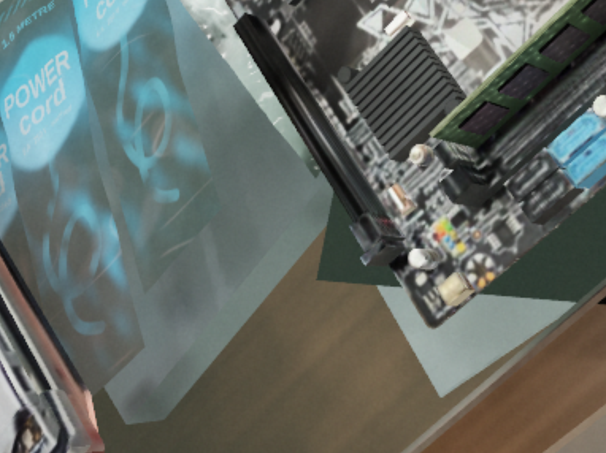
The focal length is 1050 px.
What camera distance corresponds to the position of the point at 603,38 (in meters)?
0.286

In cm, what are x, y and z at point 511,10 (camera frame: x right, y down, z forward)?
(6.3, -6.5, 31.1)

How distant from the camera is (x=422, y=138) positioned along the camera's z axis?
324 millimetres

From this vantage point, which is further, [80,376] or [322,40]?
[80,376]

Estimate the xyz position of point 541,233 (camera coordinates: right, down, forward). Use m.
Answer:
(0.069, 0.002, 0.301)

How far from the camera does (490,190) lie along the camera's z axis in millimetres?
308

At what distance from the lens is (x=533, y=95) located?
29.8 cm

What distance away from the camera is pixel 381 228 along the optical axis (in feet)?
1.055

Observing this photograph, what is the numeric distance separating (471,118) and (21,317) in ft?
0.736

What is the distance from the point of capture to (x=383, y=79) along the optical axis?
330 mm

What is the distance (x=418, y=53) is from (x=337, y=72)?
3.8cm

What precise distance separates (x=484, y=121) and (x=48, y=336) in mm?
219

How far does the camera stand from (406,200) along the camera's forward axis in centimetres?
32.7

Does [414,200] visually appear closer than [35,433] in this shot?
Yes

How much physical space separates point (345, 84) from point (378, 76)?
0.020m

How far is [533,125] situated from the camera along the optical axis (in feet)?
0.978
